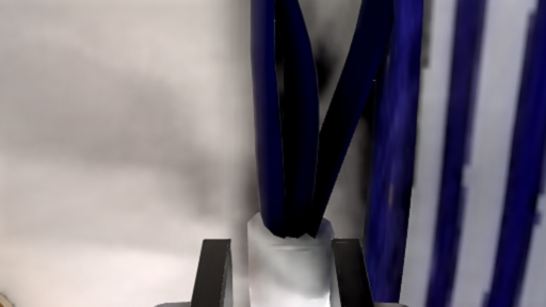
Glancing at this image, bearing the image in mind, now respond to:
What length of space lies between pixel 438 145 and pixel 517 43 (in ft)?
0.104

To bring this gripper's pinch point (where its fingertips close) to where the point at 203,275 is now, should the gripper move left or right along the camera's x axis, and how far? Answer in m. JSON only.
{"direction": "left", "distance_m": 0.020}

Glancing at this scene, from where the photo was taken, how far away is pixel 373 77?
17.9 centimetres

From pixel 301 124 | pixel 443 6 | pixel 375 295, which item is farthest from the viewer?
pixel 375 295

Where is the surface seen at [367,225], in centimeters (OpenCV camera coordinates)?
(3.0, 2.3, 21.1)

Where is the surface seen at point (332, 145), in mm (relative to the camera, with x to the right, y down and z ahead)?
(17, -2, 190)

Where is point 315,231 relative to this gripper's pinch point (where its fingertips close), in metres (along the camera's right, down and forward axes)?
(0.010, -0.010, 0.003)

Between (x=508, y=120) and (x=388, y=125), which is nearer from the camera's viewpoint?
(x=508, y=120)

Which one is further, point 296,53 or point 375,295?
point 375,295

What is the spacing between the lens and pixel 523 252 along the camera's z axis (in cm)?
17.2

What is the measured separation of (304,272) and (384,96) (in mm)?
55

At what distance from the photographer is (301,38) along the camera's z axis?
17.1cm

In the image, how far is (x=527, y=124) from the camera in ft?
0.529

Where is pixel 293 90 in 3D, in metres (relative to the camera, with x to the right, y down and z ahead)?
(0.006, -0.018, 0.182)

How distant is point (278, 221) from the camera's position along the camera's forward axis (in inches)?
7.48

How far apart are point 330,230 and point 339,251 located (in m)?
0.019

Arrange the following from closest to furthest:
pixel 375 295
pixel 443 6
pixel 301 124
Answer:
pixel 443 6
pixel 301 124
pixel 375 295

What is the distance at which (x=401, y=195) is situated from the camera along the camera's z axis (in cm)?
18.1

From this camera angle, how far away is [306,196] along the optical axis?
0.188 meters

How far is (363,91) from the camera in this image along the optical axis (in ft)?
0.593

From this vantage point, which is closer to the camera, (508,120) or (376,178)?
(508,120)

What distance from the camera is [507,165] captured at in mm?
166

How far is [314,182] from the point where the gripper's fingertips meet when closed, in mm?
26

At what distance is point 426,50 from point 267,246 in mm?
70

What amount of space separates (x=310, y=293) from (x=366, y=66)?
0.219 feet
